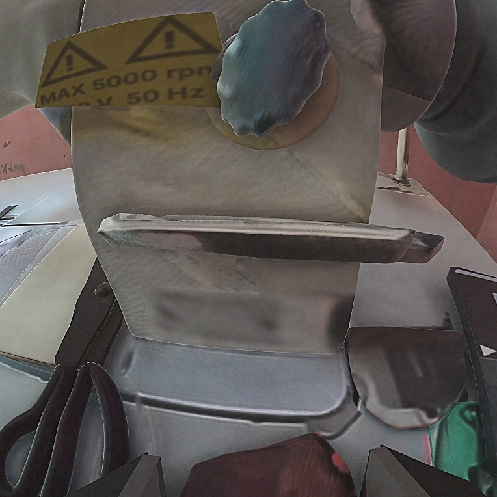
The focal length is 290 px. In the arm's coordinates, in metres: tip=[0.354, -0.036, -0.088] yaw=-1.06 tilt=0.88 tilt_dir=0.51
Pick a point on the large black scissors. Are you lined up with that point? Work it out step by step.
Large black scissors: pixel (94, 323)
Going straight down, the gripper lands at: (263, 479)
Offset right in the image: about -0.095 m
Offset up in the image: about 0.075 m
Image right, in the arm's axes = (cos(yaw), sin(yaw)) = (cos(-1.06), sin(-1.06)) = (0.489, -0.872)
Image up, in the arm's axes = (-sin(yaw), cos(yaw)) = (0.872, 0.489)
Move = offset right * image right + offset up * image up = -0.095 * (0.489, -0.872) + 0.075 * (0.872, 0.489) = (0.019, 0.120) m
Target = tip + move = (0.354, -0.036) + (0.019, 0.120) = (0.373, 0.084) m
Length of the move = sqrt(0.019^2 + 0.120^2) = 0.121 m
Lined up (within 0.02 m)? 0.121 >= 0.02, so no
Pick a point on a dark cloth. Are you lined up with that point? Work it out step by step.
Dark cloth: pixel (425, 374)
Going straight down, the gripper lands at: (263, 479)
Offset right in the image: about 0.090 m
Offset up in the image: about 0.041 m
Image right, in the arm's axes = (cos(yaw), sin(yaw)) = (cos(-1.06), sin(-1.06)) = (0.489, -0.872)
Image up, in the arm's axes = (-sin(yaw), cos(yaw)) = (0.872, 0.489)
Move = offset right * image right + offset up * image up = 0.090 * (0.489, -0.872) + 0.041 * (0.872, 0.489) = (0.080, -0.058) m
Target = tip + move = (0.354, -0.036) + (0.080, -0.058) = (0.434, -0.094) m
Length of the move = sqrt(0.080^2 + (-0.058)^2) = 0.099 m
Lined up (within 0.02 m)? 0.099 >= 0.02, so no
